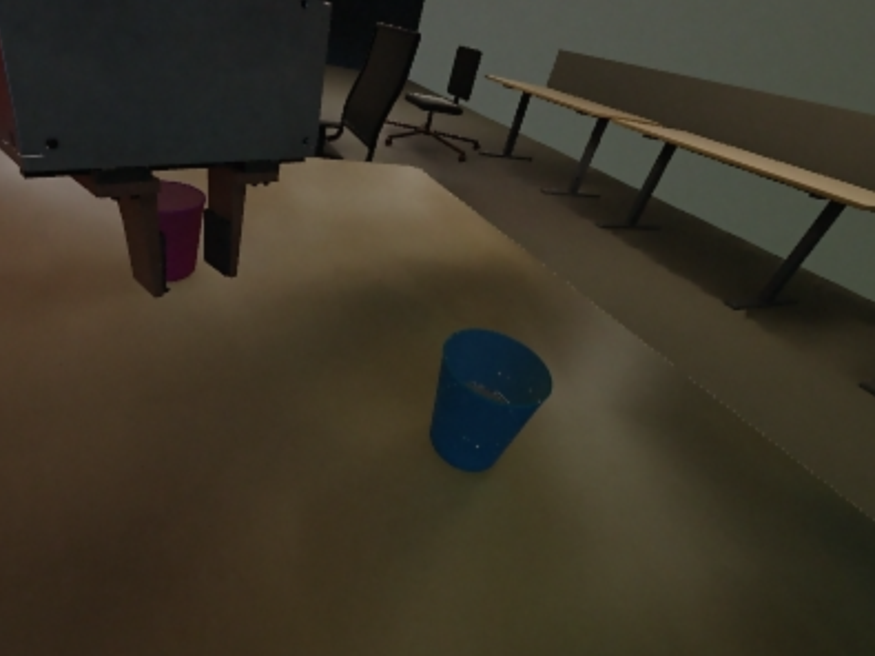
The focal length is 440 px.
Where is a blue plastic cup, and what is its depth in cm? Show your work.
Location: (486, 388)
Edges: (480, 471), (502, 334)
Apparent size = sqrt((502 - 480)^2 + (471 - 334)^2) = 139 px
Real size: about 9.8 cm
Distance = focal length * real size / apparent size = 440 * 9.8 / 139 = 31.0 cm
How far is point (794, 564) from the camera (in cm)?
30.3
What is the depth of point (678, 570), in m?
0.28
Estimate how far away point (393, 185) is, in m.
0.83
